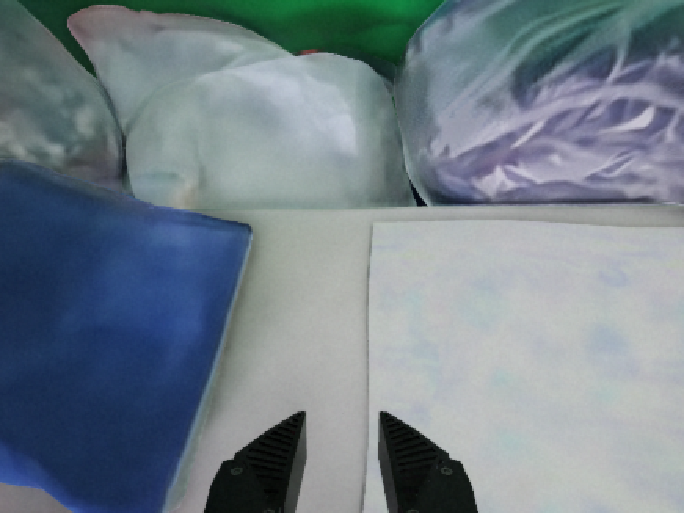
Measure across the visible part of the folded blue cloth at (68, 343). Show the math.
Actual span: about 20.3 cm
Edge pixels: (28, 487), (112, 189)
Span in the image = sqrt((112 - 28)^2 + (487 - 189)^2) = 310 px
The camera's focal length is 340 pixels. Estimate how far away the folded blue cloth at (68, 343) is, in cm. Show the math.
Depth = focal length * actual span / span in the image = 340 * 20.3 / 310 = 22.3 cm
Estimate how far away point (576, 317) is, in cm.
24.5
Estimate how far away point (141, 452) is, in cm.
22.0
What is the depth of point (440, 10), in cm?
29.3
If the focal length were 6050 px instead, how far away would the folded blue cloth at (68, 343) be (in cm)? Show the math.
Depth = focal length * actual span / span in the image = 6050 * 20.3 / 310 = 396.2 cm
